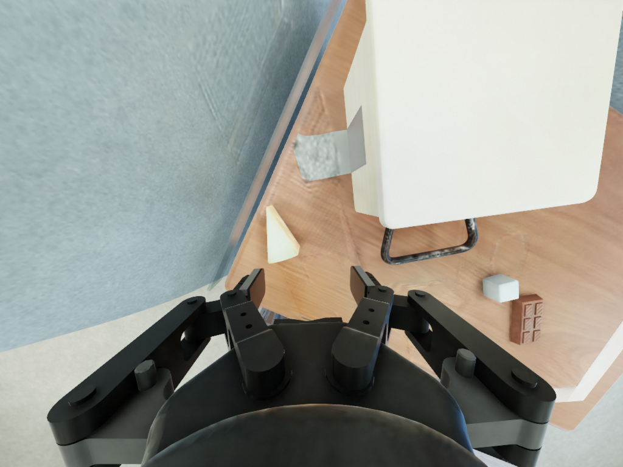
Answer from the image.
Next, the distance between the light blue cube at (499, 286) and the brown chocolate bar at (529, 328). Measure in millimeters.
Approximately 92 mm.
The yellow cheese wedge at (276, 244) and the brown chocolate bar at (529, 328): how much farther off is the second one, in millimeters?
Approximately 52 mm.
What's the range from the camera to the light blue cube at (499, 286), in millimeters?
Approximately 226 mm.
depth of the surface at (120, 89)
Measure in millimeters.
Approximately 135 mm.
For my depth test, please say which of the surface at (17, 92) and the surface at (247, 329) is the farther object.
The surface at (17, 92).
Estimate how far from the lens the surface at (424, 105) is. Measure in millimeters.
Approximately 115 mm.
